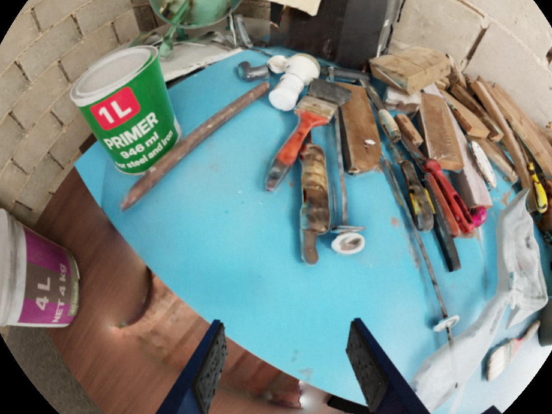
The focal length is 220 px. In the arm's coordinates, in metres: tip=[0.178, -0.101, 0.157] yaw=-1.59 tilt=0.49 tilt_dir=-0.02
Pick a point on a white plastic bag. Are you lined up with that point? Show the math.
White plastic bag: pixel (516, 252)
Where the gripper would land: (285, 325)
Error right in the picture ≈ 0.362 m
Error up in the picture ≈ 0.026 m
Picture right, in the arm's axes = (cos(yaw), sin(yaw)) = (cos(-1.59), sin(-1.59)) = (-0.019, -1.000)
Picture up, in the arm's axes = (-sin(yaw), cos(yaw)) = (1.000, -0.019)
Move = error right × picture right + error up × picture up = 0.362 × (-0.019, -1.000) + 0.026 × (1.000, -0.019) = (0.019, -0.362) m
Goal = tip + move = (0.178, -0.101) + (0.019, -0.362) = (0.197, -0.463) m
Length of the move = √(0.019² + (-0.362)²) = 0.362 m
Lined up (within 0.02 m)? 0.362 ≥ 0.02, so no
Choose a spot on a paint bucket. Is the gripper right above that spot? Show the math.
Paint bucket: pixel (60, 285)
Where the gripper would land: (285, 325)
Error right in the picture ≈ -0.420 m
Error up in the picture ≈ -0.023 m, ignoring height (the point only appears above the landing spot because of the viewpoint)
Picture right, in the arm's axes = (cos(yaw), sin(yaw)) = (cos(-1.59), sin(-1.59)) = (-0.019, -1.000)
Picture up, in the arm's axes = (-sin(yaw), cos(yaw)) = (1.000, -0.019)
Move = error right × picture right + error up × picture up = -0.420 × (-0.019, -1.000) + (-0.023) × (1.000, -0.019) = (-0.015, 0.420) m
Goal = tip + move = (0.178, -0.101) + (-0.015, 0.420) = (0.163, 0.319) m
Length of the move = √((-0.015)² + 0.420²) = 0.420 m
Lined up (within 0.02 m)? 0.420 ≥ 0.02, so no
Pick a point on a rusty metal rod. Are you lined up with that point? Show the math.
Rusty metal rod: pixel (226, 112)
Where the gripper would land: (285, 325)
Error right in the picture ≈ -0.077 m
Error up in the picture ≈ 0.251 m
Picture right, in the arm's axes = (cos(yaw), sin(yaw)) = (cos(-1.59), sin(-1.59)) = (-0.019, -1.000)
Picture up, in the arm's axes = (-sin(yaw), cos(yaw)) = (1.000, -0.019)
Move = error right × picture right + error up × picture up = -0.077 × (-0.019, -1.000) + 0.251 × (1.000, -0.019) = (0.252, 0.072) m
Goal = tip + move = (0.178, -0.101) + (0.252, 0.072) = (0.430, -0.029) m
Length of the move = √(0.252² + 0.072²) = 0.262 m
Lined up (within 0.02 m)? 0.262 ≥ 0.02, so no
